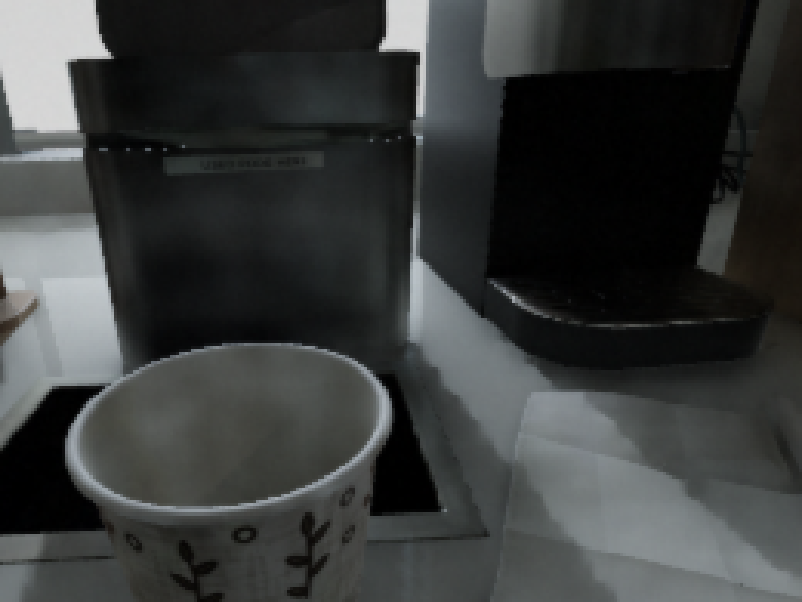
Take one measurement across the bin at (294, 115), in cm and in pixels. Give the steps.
Real size ≈ 22.1 cm
Edges: (86, 144), (412, 124)
Apparent size = √((412 - 86)² + (144 - 124)²) = 327 px
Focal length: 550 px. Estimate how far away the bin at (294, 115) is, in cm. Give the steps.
Distance from the camera = focal length × real size / apparent size = 550 × 22.1 / 327 = 37.2 cm
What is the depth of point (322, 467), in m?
0.198
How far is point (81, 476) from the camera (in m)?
0.128
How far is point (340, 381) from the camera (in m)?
0.182
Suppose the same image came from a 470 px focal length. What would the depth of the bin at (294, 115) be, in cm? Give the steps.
Distance from the camera = focal length × real size / apparent size = 470 × 22.1 / 327 = 31.8 cm
